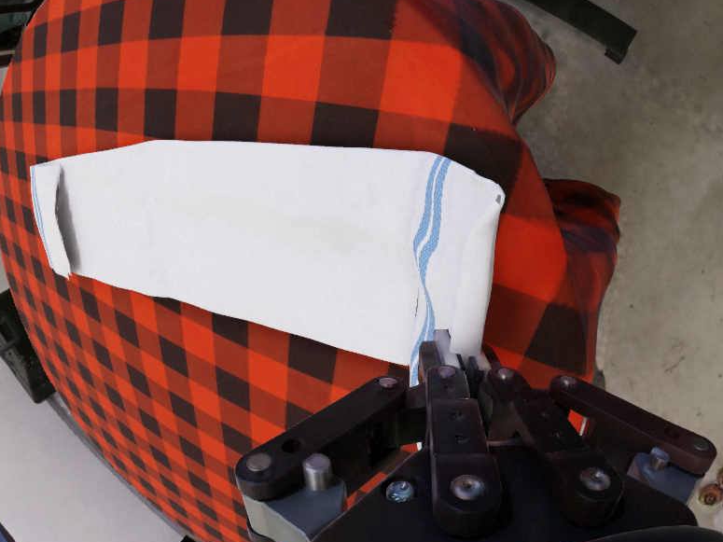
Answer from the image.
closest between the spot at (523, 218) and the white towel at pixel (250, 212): the spot at (523, 218)
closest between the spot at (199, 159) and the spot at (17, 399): the spot at (199, 159)
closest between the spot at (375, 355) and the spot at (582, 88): the spot at (375, 355)
